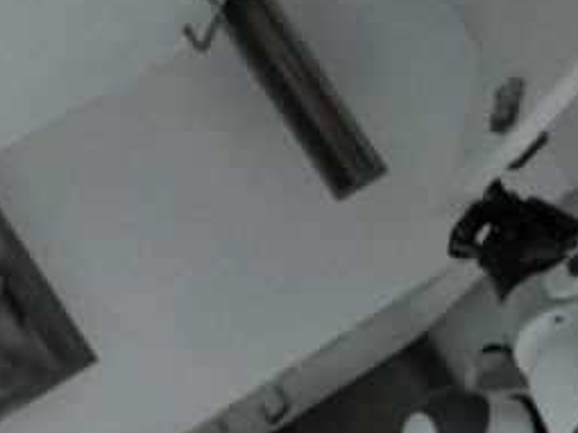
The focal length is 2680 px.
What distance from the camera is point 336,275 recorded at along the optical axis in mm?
2972

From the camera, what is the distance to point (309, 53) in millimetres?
3037

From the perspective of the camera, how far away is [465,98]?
10.043 ft

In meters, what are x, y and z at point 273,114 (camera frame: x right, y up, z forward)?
(-0.018, 0.114, 3.009)

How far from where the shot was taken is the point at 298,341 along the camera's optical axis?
2.942m

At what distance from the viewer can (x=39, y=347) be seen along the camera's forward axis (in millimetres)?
3069

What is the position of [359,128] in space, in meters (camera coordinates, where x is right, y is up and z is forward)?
(0.079, 0.100, 3.024)

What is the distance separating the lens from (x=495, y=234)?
242.4cm

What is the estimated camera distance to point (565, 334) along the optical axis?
228.2cm

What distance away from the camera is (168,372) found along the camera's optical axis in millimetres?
2903

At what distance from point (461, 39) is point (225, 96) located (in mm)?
288

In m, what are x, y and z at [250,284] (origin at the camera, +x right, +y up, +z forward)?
(-0.042, -0.075, 2.949)

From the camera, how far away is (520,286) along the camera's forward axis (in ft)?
7.670
